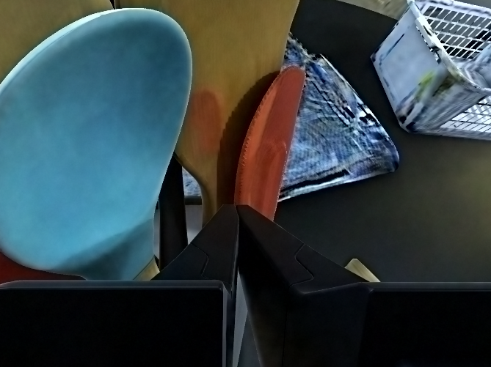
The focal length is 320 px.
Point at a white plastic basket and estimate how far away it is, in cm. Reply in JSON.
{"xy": [448, 109], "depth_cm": 42.3}
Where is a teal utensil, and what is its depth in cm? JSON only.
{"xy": [94, 94], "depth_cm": 7.3}
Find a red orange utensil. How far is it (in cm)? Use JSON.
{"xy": [267, 147], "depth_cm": 13.6}
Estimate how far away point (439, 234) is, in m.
0.39
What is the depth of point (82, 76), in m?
0.06
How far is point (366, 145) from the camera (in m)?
0.43
